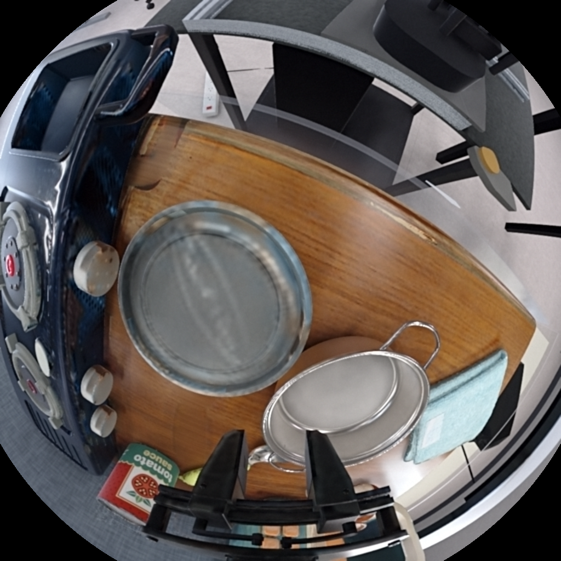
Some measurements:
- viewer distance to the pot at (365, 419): 138 millimeters.
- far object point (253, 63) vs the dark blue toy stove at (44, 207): Point (253, 63).
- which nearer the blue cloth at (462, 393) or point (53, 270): Point (53, 270).
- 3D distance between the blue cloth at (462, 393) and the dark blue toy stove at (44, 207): 320 millimeters.
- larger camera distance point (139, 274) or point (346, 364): Point (346, 364).
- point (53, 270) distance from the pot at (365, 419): 226 millimeters.
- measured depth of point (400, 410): 120 millimeters.
